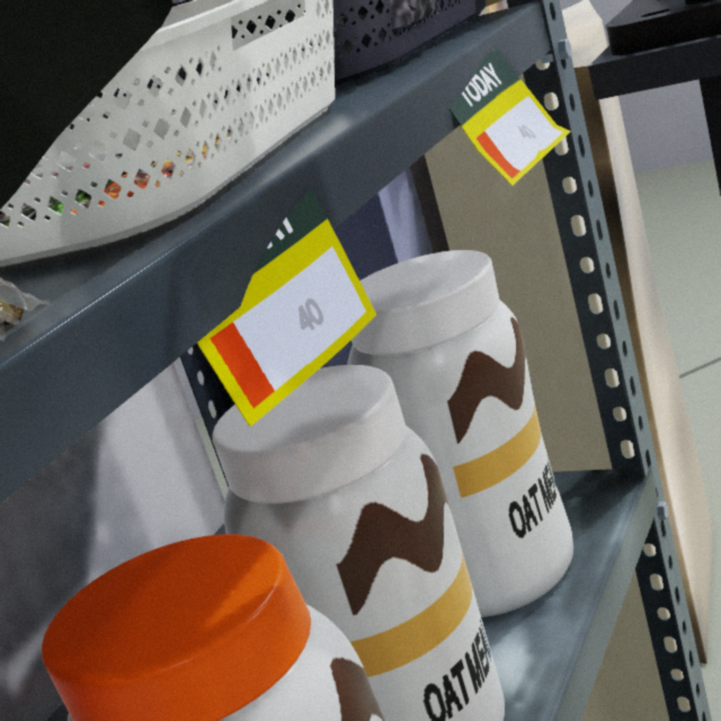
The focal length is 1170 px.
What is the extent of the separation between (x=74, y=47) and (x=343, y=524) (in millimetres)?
332

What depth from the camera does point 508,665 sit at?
29.29 inches

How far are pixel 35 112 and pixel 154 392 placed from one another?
26.93 inches

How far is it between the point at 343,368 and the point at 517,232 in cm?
49.3

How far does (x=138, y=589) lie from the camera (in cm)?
50.6

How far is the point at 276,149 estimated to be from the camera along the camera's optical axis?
536 mm

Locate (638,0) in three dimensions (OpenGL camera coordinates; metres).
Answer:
(0.104, 0.134, -0.436)

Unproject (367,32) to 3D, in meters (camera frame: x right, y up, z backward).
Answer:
(0.004, 0.186, -0.660)

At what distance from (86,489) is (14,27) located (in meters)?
0.641

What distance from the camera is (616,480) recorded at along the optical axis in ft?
3.012

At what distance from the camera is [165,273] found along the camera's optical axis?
0.401 m

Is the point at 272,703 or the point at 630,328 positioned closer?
the point at 272,703

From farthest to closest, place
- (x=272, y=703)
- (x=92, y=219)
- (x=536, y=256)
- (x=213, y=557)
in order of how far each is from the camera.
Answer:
1. (x=536, y=256)
2. (x=213, y=557)
3. (x=272, y=703)
4. (x=92, y=219)

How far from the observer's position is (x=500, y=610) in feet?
2.598

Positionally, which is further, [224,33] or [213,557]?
[213,557]

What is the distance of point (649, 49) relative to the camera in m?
0.392

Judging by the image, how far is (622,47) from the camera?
15.61 inches
